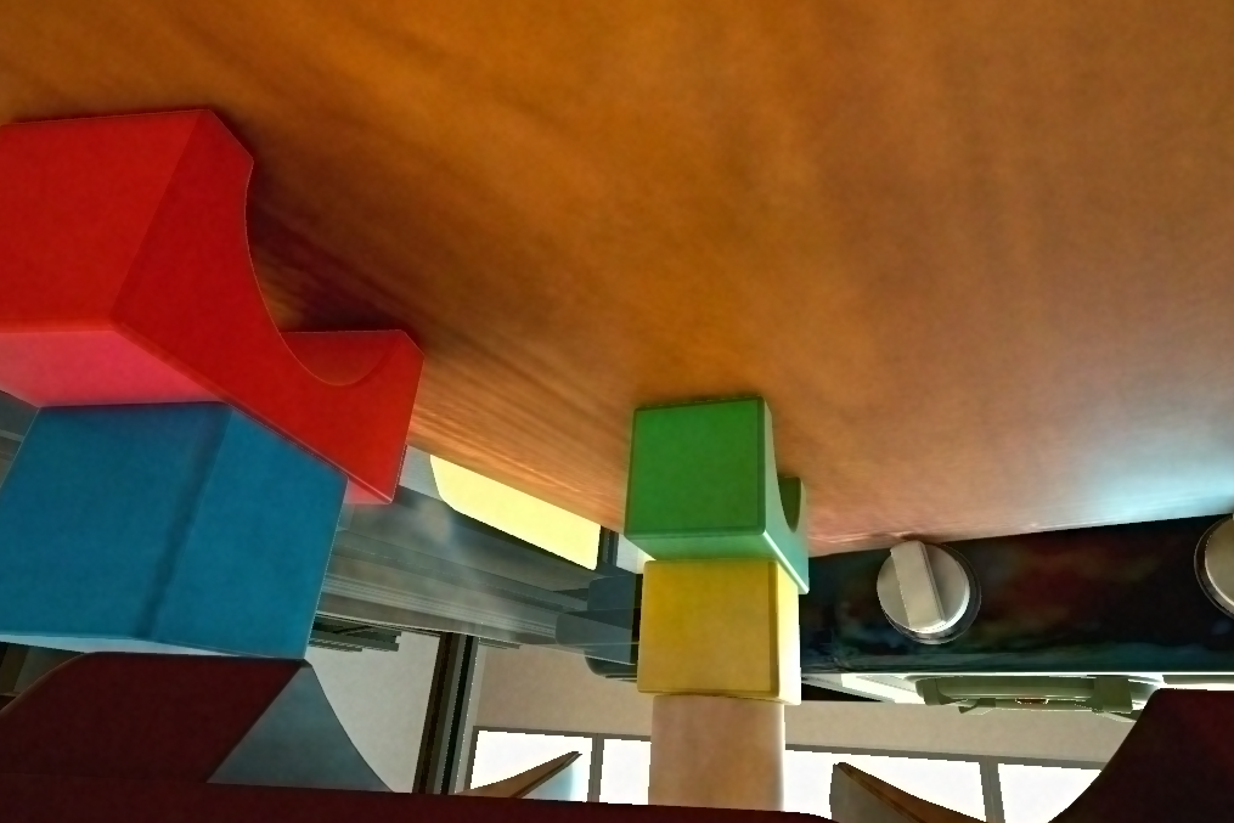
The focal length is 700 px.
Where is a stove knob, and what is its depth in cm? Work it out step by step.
Position in the image: (927, 574)
Opposite edges: (904, 627), (943, 549)
Size in pixels = sqrt((943 - 904)^2 + (627 - 549)^2) = 87 px
True size: about 2.9 cm
Depth = focal length * true size / size in pixels = 700 * 2.9 / 87 = 23.3 cm
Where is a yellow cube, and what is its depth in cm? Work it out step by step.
Position in the image: (716, 614)
Opposite edges: (639, 630), (798, 630)
Size in pixels = 798 - 639 = 159 px
True size: about 3.7 cm
Depth = focal length * true size / size in pixels = 700 * 3.7 / 159 = 16.3 cm
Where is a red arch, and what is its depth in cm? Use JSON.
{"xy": [24, 278], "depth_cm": 7.7}
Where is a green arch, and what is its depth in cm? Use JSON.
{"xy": [727, 478], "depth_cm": 14.2}
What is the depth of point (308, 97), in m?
0.084
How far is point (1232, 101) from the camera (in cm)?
7.8
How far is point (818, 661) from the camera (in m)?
0.260
